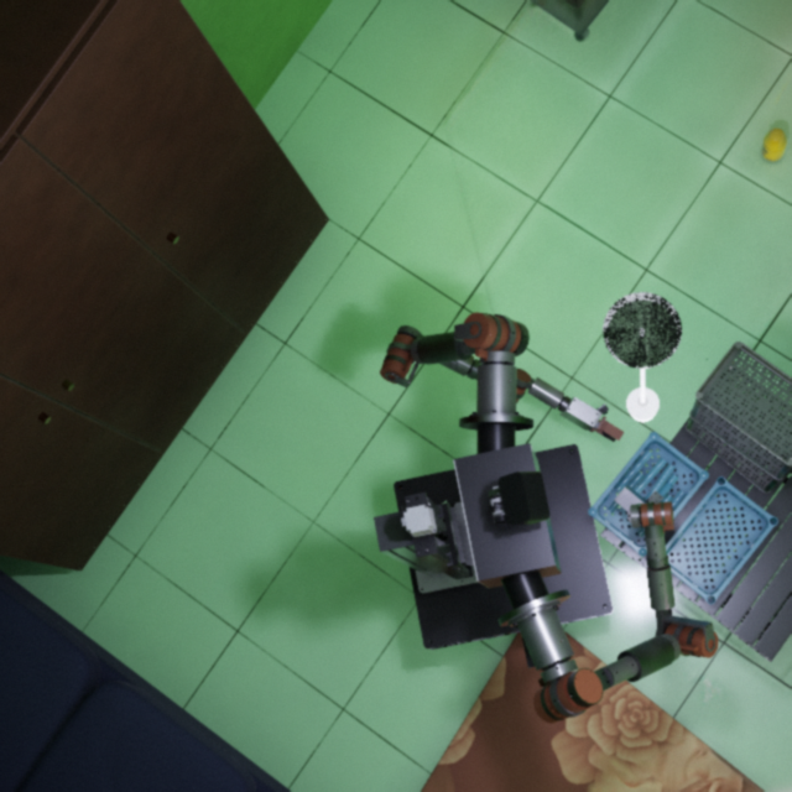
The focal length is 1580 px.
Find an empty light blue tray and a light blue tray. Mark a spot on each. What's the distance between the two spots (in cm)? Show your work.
Empty light blue tray: at (686, 529), depth ≈ 410.1 cm
Light blue tray: at (604, 498), depth ≈ 413.7 cm
Offset in the image plane ≈ 22.1 cm
Depth offset = 413.7 − 410.1 = 3.6 cm
Distance = √(offset in the image plane² + depth offset²) = √(22.1² + 3.6²) = 22.4 cm
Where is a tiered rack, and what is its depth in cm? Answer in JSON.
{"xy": [770, 437], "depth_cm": 365.7}
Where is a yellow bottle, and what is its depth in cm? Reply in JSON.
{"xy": [772, 140], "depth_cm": 463.9}
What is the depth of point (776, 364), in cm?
466.6
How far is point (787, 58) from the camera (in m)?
4.82
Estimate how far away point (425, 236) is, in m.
4.90
